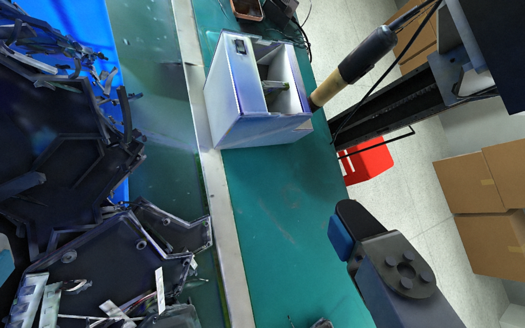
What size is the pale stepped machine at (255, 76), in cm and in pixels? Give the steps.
Physical size ≈ 18.7 cm
Endpoints: (252, 34), (261, 145)
Size in pixels = sqrt((261 - 252)^2 + (145 - 34)^2) = 111 px
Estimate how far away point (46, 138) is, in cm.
17.1
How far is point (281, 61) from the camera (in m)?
0.329
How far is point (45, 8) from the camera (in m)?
0.197
